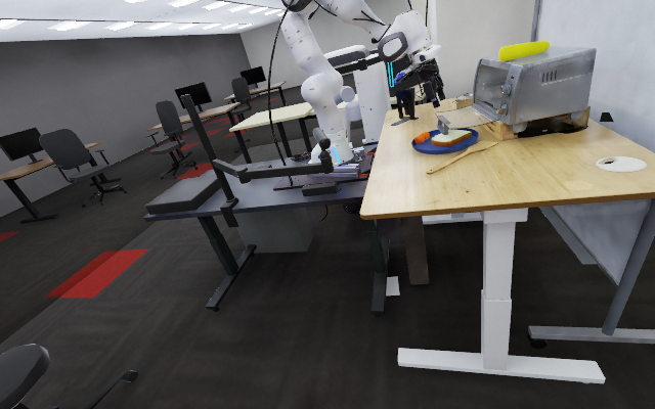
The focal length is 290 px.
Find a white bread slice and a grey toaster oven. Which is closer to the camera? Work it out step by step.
White bread slice: pixel (441, 138), depth ≈ 112.8 cm
Grey toaster oven: pixel (508, 93), depth ≈ 92.8 cm
Depths: 92.8 < 112.8
Closer to the camera: grey toaster oven
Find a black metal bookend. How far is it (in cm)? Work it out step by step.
Position in the image: (399, 94)
Endpoints: (404, 89), (404, 121)
Size in the image = 121 − 89 = 32 px
Real size ≈ 16.5 cm
Distance = focal length × real size / size in the image = 290 × 16.5 / 32 = 149.5 cm
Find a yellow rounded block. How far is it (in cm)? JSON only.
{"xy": [537, 48], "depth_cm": 94.6}
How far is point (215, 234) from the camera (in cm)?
182.8
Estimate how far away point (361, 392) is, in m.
1.203
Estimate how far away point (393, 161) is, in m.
1.116
